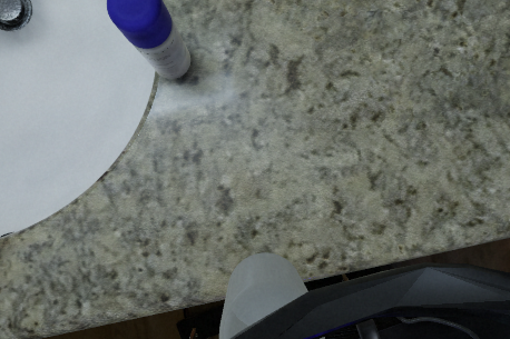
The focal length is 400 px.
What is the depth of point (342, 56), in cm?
37.7
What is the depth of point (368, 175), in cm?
37.4
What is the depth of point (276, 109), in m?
0.38
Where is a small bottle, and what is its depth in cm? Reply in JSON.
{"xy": [164, 55], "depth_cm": 31.2}
